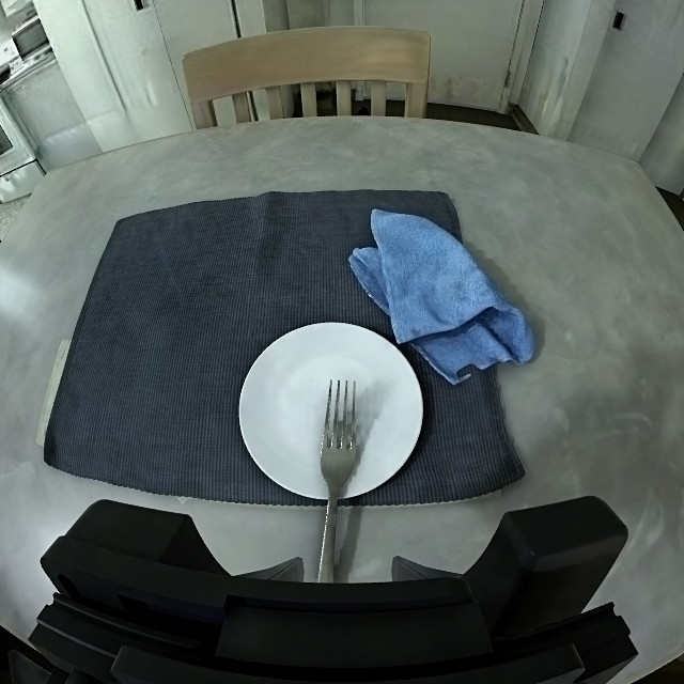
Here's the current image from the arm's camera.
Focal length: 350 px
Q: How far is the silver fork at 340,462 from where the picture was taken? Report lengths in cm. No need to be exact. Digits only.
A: 24
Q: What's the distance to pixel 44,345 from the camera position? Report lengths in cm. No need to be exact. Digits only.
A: 31
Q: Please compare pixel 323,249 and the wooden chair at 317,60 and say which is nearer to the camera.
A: pixel 323,249
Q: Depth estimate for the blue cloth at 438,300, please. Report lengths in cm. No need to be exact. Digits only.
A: 28
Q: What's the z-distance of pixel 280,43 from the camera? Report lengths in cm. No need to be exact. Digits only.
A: 43
